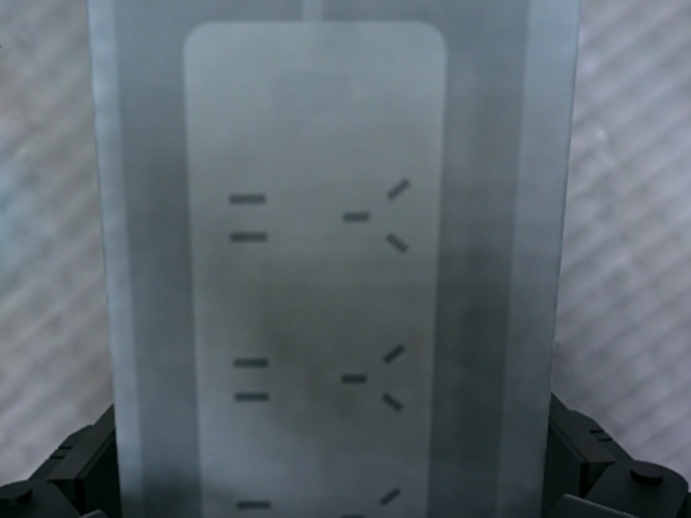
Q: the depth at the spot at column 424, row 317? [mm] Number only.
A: 100
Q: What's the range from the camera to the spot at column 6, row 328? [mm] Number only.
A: 171
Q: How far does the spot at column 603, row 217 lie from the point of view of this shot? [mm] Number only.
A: 164
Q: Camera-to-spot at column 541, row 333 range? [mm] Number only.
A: 101
